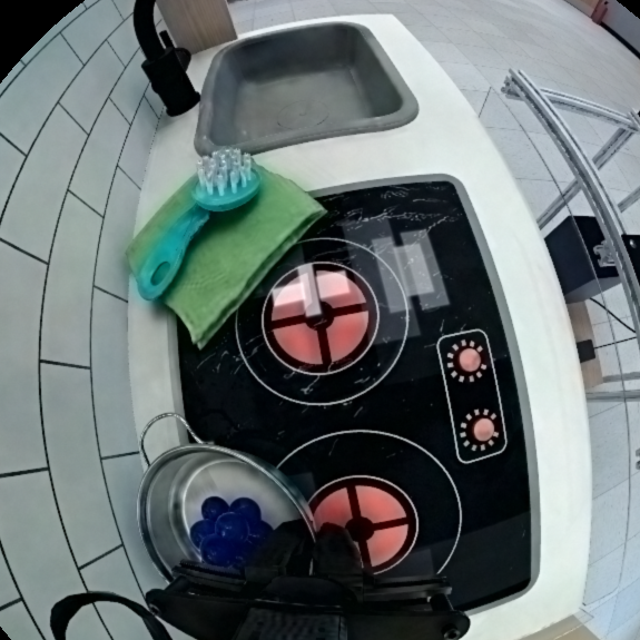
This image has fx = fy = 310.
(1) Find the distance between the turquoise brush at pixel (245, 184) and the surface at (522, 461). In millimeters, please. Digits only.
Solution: 218
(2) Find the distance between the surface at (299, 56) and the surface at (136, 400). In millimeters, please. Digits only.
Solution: 413
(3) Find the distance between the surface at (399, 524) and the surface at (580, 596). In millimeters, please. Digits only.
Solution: 171
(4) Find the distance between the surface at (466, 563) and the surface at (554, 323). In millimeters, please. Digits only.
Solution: 150
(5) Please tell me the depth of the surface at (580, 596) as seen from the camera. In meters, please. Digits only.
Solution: 0.090
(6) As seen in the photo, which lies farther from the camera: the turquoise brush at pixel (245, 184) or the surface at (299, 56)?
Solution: surface at (299, 56)
